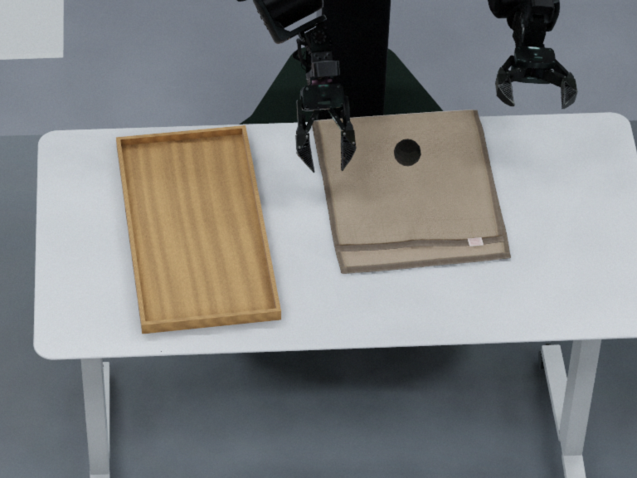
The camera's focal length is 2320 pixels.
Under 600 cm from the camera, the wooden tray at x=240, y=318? Yes
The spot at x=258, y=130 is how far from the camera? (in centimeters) Roughly 467 cm.
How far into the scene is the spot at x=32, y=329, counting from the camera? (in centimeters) It's roughly 533 cm from the lens.
